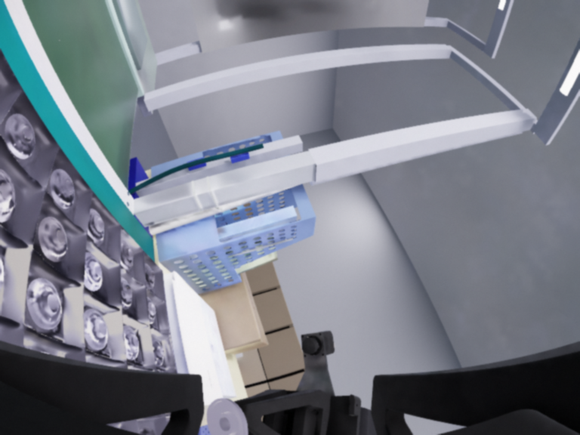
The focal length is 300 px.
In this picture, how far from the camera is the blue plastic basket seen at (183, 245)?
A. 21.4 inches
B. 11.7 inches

A. 21.4 inches

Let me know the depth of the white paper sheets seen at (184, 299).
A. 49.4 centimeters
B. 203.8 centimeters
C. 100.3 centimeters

A. 49.4 centimeters

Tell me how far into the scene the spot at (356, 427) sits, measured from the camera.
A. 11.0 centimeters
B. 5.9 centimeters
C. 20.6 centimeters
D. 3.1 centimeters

C. 20.6 centimeters

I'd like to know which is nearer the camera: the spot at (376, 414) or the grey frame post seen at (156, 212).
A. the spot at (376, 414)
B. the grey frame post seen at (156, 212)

A. the spot at (376, 414)

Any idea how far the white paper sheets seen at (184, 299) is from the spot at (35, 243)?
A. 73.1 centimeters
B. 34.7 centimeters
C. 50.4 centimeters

B. 34.7 centimeters

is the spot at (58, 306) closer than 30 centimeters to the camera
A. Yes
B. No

A. Yes

